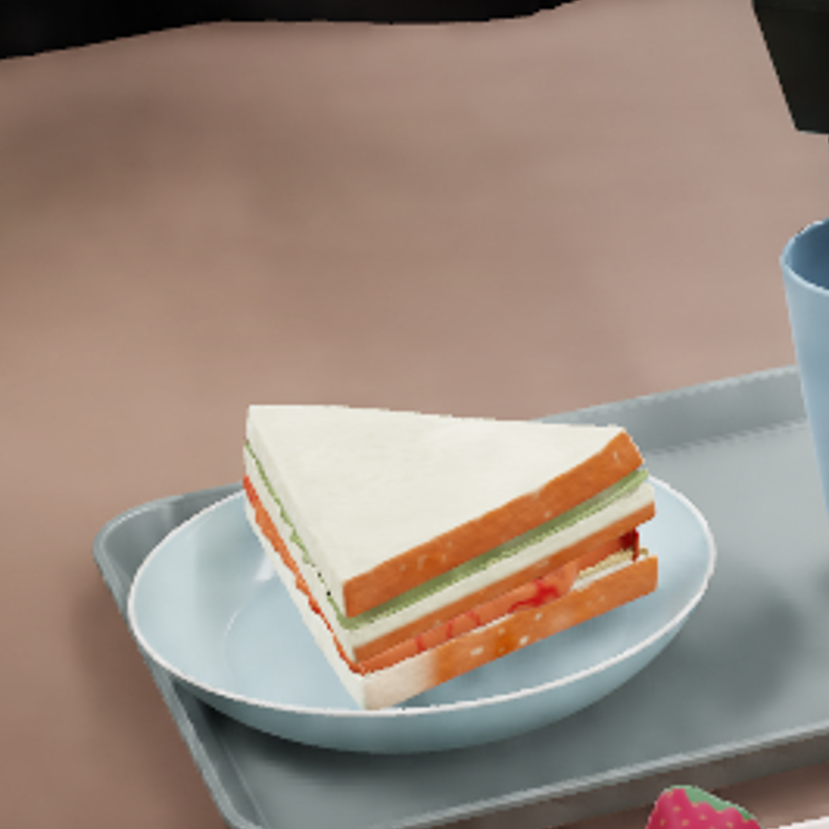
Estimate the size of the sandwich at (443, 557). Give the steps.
Real size ≈ 12.1 cm
Opposite edges: (271, 557), (656, 557)
Apparent size = 656 − 271 = 385 px
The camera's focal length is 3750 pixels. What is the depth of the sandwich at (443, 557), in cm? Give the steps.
Depth = focal length × real size / apparent size = 3750 × 12.1 / 385 = 117.9 cm
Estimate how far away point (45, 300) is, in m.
1.506
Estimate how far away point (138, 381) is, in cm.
142.1
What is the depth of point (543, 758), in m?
1.120
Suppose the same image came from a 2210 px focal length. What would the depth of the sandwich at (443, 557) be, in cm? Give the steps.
Depth = focal length × real size / apparent size = 2210 × 12.1 / 385 = 69.5 cm
